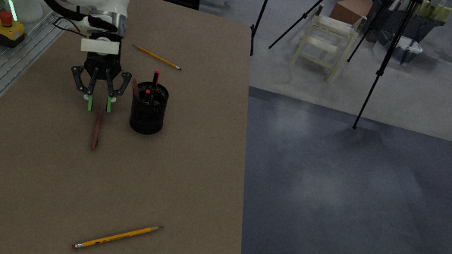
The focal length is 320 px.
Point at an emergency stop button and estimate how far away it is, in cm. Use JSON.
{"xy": [7, 29], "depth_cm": 105.5}
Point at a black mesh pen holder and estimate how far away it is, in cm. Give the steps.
Pixel: (137, 114)
Edge pixels: (132, 104), (165, 111)
Apparent size = √((165 − 132)² + (111 − 104)²) = 34 px
Actual size ≈ 7.9 cm
Depth = focal length × actual size ÷ apparent size = 320 × 7.9 ÷ 34 = 74.4 cm
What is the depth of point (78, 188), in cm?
63.4
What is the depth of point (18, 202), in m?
0.586
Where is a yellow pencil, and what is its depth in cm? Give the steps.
Pixel: (89, 243)
Edge pixels: (72, 247), (163, 226)
Apparent size = √((163 − 72)² + (247 − 226)²) = 93 px
Actual size ≈ 16.1 cm
Depth = focal length × actual size ÷ apparent size = 320 × 16.1 ÷ 93 = 55.4 cm
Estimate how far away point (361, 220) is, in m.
1.868
